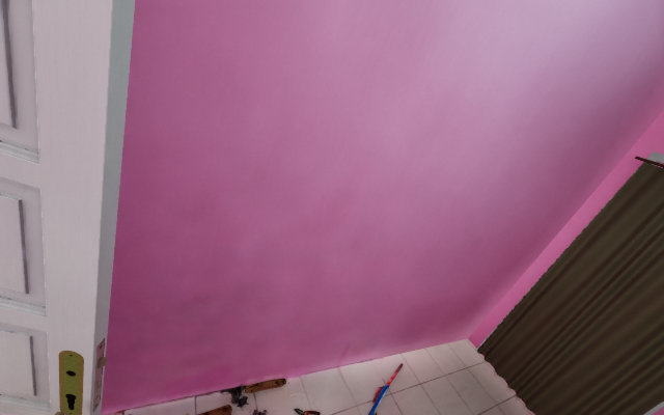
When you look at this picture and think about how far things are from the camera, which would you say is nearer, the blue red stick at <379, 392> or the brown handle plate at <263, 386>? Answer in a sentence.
In this photo, of the blue red stick at <379, 392> and the brown handle plate at <263, 386>, the one closer to the camera is the brown handle plate.

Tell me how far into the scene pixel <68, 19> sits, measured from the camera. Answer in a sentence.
The distance between the camera and pixel <68, 19> comes out to 0.31 m.

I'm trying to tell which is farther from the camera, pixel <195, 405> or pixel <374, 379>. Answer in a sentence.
When pixel <195, 405> and pixel <374, 379> are compared by camera distance, the farther is pixel <374, 379>.

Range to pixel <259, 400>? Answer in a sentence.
Pixel <259, 400> has a depth from the camera of 1.54 m.

